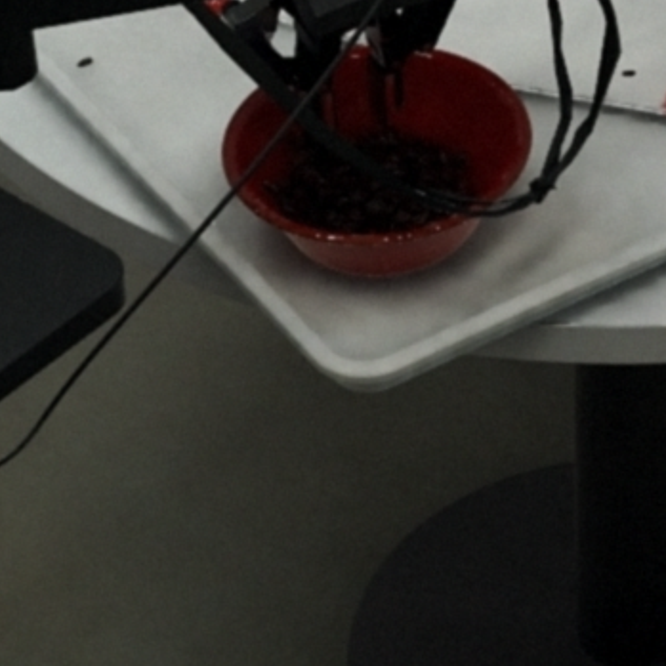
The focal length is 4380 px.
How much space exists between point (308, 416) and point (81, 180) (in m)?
0.936

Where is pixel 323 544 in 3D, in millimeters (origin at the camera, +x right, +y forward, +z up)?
(-7, 3192, -154)

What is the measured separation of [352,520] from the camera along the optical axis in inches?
126.36

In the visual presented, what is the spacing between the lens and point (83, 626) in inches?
123.66

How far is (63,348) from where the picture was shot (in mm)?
2040

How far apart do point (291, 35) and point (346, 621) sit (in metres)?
0.772

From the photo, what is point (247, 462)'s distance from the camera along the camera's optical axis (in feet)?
10.697

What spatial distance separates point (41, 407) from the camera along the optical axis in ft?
10.882

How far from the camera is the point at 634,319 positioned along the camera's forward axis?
2271 millimetres

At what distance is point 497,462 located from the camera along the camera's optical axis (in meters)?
3.247

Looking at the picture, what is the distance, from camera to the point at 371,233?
2294 mm

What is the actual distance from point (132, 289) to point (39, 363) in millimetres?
1385

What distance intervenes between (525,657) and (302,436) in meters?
0.312

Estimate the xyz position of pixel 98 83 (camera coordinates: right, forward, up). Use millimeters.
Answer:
(-130, 2433, 139)

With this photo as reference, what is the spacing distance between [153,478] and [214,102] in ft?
2.862

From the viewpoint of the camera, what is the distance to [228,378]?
10.927 ft

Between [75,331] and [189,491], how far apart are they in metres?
1.205

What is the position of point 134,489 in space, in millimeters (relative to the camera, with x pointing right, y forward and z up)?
(-147, 3245, -116)
